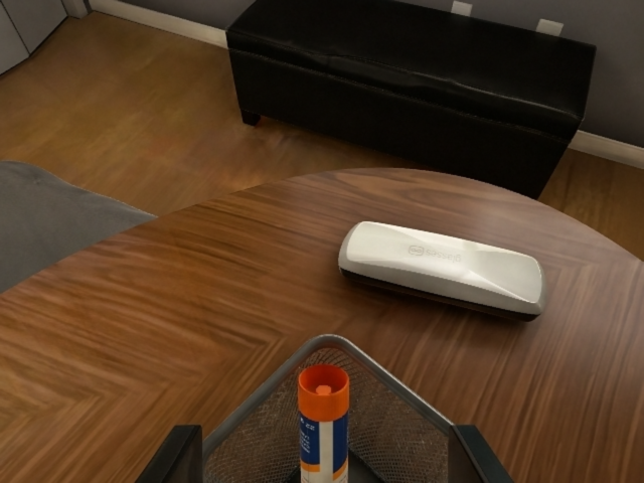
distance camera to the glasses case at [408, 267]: 36.9 centimetres
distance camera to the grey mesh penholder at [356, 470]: 30.5 centimetres
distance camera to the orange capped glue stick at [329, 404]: 23.2 centimetres
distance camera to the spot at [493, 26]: 166.7 centimetres
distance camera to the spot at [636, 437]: 31.6 centimetres
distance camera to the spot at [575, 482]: 29.9 centimetres
